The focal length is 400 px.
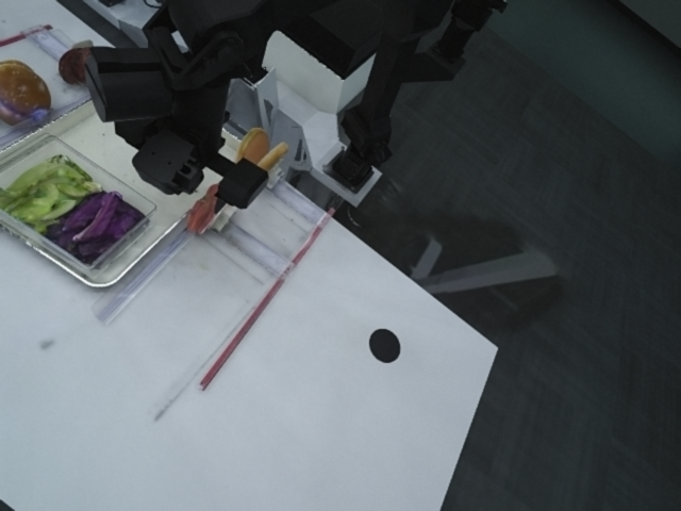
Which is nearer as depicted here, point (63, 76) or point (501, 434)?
point (63, 76)

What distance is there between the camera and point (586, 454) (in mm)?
1658

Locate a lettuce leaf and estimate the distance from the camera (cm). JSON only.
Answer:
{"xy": [73, 191], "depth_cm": 60.1}

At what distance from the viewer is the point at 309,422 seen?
1.947ft

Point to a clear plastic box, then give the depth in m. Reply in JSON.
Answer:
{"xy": [35, 151], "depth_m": 0.584}

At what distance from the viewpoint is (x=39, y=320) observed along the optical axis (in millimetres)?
530

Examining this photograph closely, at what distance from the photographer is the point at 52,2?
779 mm

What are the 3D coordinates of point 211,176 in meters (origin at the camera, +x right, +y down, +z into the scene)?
(-0.232, -0.142, 0.724)

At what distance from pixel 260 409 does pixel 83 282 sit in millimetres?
307

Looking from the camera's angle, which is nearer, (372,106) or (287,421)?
(287,421)

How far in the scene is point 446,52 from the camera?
115.2 cm

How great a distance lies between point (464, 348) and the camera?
754 mm

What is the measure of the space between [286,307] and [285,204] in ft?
0.667

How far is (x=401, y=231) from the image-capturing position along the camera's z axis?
6.084 feet

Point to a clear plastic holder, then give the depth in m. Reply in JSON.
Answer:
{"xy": [252, 247], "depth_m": 0.686}

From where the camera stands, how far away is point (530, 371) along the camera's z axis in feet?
5.745

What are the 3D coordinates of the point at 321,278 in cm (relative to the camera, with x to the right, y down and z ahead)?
(-3.3, 4.0, 71.3)

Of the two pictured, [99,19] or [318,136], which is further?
[99,19]

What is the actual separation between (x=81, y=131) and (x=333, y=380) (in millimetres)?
584

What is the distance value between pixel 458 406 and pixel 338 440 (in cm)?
22.7
